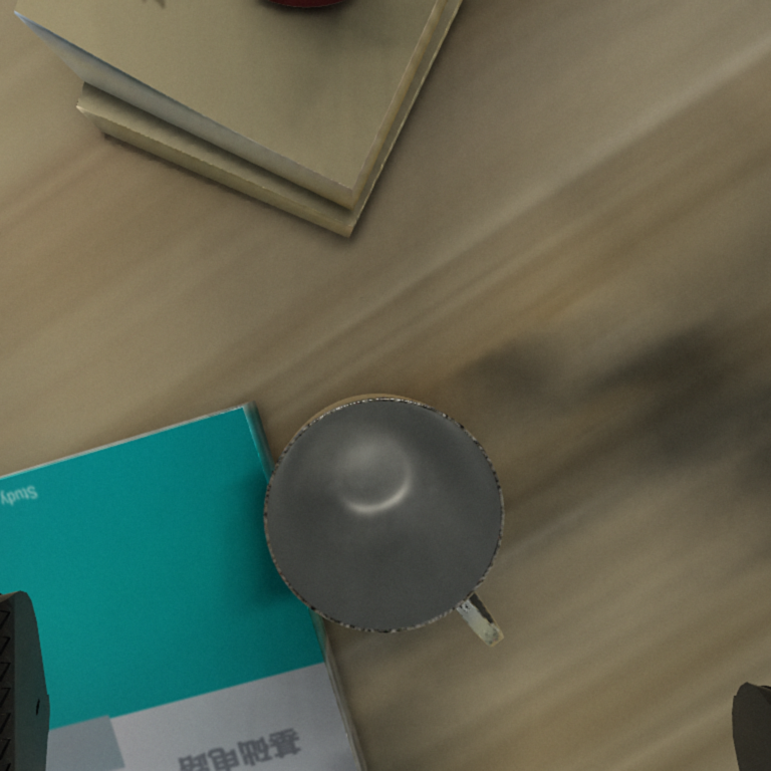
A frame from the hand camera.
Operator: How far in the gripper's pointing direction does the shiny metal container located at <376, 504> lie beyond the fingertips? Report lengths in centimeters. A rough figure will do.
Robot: ~10 centimeters
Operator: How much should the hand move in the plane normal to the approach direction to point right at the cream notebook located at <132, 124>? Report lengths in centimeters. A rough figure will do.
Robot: 10 centimeters to the left, 17 centimeters up
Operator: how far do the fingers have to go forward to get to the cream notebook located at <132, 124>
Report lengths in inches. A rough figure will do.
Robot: ~3 inches
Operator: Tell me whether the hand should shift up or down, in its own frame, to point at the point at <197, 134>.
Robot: up
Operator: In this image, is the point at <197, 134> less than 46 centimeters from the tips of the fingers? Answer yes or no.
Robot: yes
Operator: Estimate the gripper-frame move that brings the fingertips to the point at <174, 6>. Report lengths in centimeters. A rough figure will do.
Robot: 7 centimeters to the left, 19 centimeters up, 5 centimeters forward
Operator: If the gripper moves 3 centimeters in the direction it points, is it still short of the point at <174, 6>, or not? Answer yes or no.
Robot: yes
